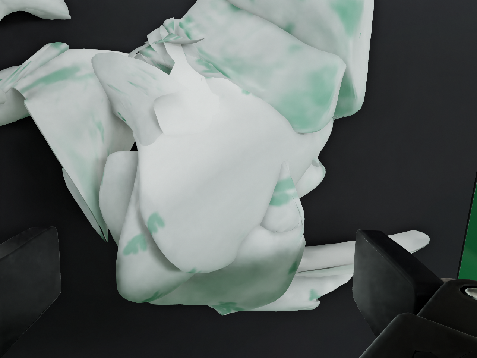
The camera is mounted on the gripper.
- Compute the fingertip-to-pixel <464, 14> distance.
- 12.6 cm
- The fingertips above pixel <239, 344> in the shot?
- yes
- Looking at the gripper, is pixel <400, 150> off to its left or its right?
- right
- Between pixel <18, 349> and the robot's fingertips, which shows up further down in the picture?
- pixel <18, 349>
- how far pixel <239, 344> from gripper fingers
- 7.7 cm
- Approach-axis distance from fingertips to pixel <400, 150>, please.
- 3.6 cm
